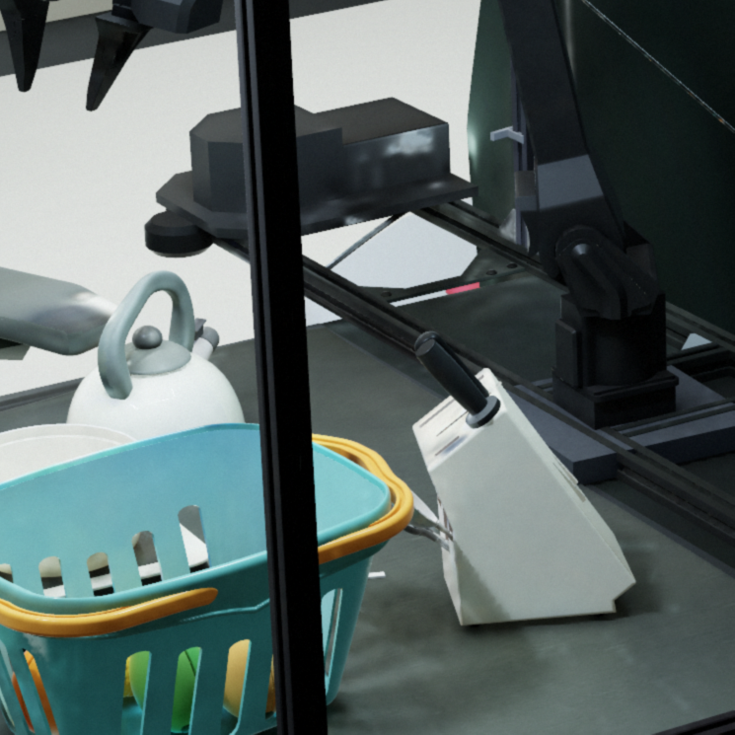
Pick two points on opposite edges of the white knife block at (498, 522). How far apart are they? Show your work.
Physical span: about 14.5 cm
Edge pixels: (426, 415), (562, 616)
Apparent span = sqrt((562 - 426)^2 + (616 - 415)^2) = 243 px
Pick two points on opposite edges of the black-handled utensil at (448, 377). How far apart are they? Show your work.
Physical span: about 6.0 cm
Edge pixels: (419, 348), (491, 420)
Apparent span = sqrt((491 - 419)^2 + (420 - 348)^2) = 102 px
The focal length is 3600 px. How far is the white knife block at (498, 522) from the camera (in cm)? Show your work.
Distance = focal length * physical span / apparent span = 3600 * 14.5 / 243 = 214.8 cm
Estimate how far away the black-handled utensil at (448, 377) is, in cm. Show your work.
Distance = focal length * physical span / apparent span = 3600 * 6.0 / 102 = 211.8 cm
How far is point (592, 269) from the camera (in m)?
2.336
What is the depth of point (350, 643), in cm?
205.3
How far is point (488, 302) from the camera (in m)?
2.683
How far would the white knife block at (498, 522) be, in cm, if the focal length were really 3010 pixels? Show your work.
Distance = focal length * physical span / apparent span = 3010 * 14.5 / 243 = 179.6 cm
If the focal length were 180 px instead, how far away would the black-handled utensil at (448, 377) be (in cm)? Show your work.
Distance = focal length * physical span / apparent span = 180 * 6.0 / 102 = 10.6 cm
